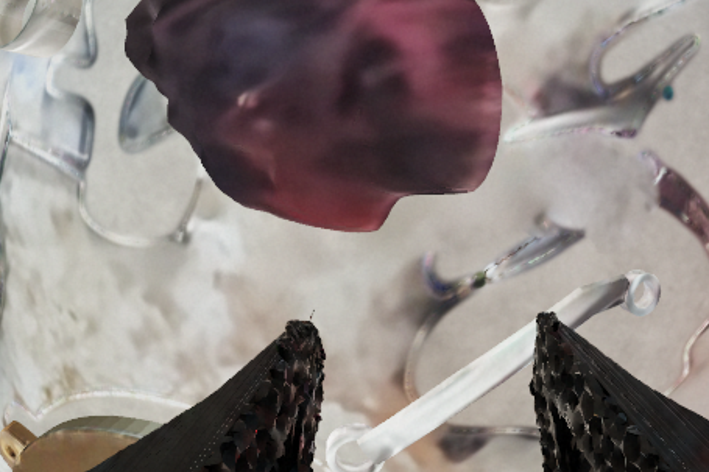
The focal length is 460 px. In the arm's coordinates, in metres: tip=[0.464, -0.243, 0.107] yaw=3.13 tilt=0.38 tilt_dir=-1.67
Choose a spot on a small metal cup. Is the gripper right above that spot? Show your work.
Small metal cup: pixel (28, 25)
Spot straight below the gripper: (413, 242)
Offset right in the image ≈ -0.184 m
Offset up in the image ≈ 0.115 m
Image right, in the arm's axes = (cos(yaw), sin(yaw)) = (cos(3.13), sin(3.13)) = (-1.000, 0.012)
Image up, in the arm's axes = (-sin(yaw), cos(yaw)) = (-0.012, -1.000)
Move = offset right × image right + offset up × image up = -0.184 × (-1.000, 0.012) + 0.115 × (-0.012, -1.000) = (0.183, -0.117) m
Target = tip + move = (0.464, -0.243) + (0.183, -0.117) = (0.647, -0.360) m
Distance to move = √(0.183² + (-0.117)²) = 0.217 m
Lined up (within 0.02 m)? 0.217 ≥ 0.02, so no
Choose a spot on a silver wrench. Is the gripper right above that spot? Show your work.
Silver wrench: pixel (427, 408)
Spot straight below the gripper: (413, 242)
Offset right in the image ≈ 0.005 m
Offset up in the image ≈ -0.075 m
Image right, in the arm's axes = (cos(yaw), sin(yaw)) = (cos(3.13), sin(3.13)) = (-1.000, 0.012)
Image up, in the arm's axes = (-sin(yaw), cos(yaw)) = (-0.012, -1.000)
Move = offset right × image right + offset up × image up = 0.005 × (-1.000, 0.012) + (-0.075) × (-0.012, -1.000) = (-0.004, 0.075) m
Target = tip + move = (0.464, -0.243) + (-0.004, 0.075) = (0.460, -0.168) m
Distance to move = √((-0.004)² + 0.075²) = 0.075 m
Lined up (within 0.02 m)? 0.075 ≥ 0.02, so no
